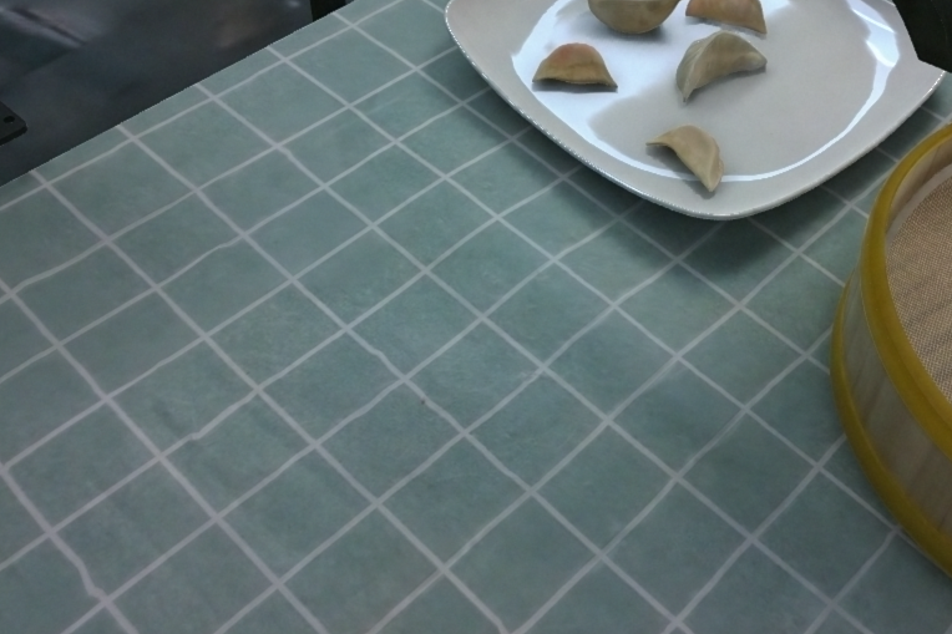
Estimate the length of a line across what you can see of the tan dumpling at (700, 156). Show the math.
Real size ≈ 3.7 cm
Opposite edges: (668, 131), (723, 173)
Size in pixels = sqrt((723 - 668)^2 + (173 - 131)^2) = 69 px
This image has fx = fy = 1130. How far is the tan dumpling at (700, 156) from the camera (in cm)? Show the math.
Depth = focal length * real size / size in pixels = 1130 * 3.7 / 69 = 60.6 cm
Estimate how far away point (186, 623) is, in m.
0.41
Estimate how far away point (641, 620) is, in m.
0.43
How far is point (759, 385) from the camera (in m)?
0.51
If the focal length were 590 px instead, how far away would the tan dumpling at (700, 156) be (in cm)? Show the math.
Depth = focal length * real size / size in pixels = 590 * 3.7 / 69 = 31.6 cm
